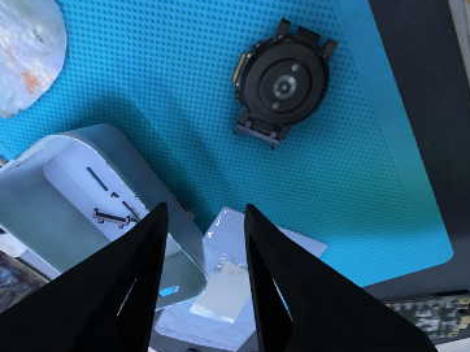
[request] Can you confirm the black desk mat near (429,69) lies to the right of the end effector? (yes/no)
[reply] yes
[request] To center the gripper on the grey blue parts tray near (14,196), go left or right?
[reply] left
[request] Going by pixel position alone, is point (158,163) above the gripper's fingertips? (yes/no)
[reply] yes
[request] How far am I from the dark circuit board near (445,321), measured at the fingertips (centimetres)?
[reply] 26.9
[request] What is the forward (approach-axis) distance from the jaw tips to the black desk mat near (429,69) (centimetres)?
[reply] 4.7
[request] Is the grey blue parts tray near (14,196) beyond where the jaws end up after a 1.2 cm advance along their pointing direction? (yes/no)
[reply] yes
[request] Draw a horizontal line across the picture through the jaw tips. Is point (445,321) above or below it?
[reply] below
